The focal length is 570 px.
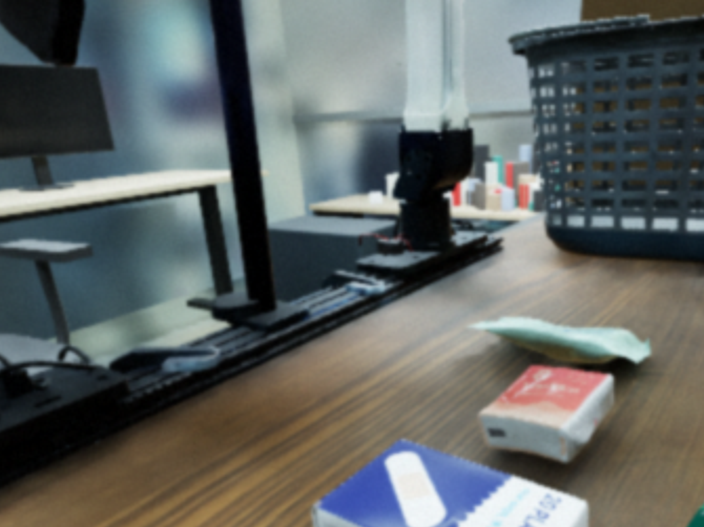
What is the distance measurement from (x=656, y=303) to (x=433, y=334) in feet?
0.751

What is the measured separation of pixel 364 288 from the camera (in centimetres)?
58.2

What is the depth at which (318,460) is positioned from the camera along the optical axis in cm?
33.3

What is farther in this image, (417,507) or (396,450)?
(396,450)

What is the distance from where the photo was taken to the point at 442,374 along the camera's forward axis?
16.76 inches

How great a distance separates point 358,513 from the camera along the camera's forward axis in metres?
0.240

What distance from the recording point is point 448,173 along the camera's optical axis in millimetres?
635

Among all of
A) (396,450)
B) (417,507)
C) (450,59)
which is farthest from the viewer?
(450,59)

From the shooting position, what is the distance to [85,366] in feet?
1.281

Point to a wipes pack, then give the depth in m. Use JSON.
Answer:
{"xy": [560, 343], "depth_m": 0.393}

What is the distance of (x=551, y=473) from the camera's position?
11.45 inches

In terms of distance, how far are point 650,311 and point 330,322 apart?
30.6cm

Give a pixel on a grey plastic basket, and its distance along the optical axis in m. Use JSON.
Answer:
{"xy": [602, 55], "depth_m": 0.615}

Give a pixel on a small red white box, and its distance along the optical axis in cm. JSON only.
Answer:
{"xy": [551, 414], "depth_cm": 29.1}

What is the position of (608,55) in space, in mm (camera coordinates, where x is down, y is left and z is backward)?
(-230, -288, -611)

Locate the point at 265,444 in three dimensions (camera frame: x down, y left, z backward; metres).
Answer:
(0.114, 0.051, -0.360)

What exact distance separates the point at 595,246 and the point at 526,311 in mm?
212

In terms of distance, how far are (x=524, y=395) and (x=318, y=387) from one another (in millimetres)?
165

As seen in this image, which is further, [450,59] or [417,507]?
[450,59]

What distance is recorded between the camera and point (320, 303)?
0.580 metres
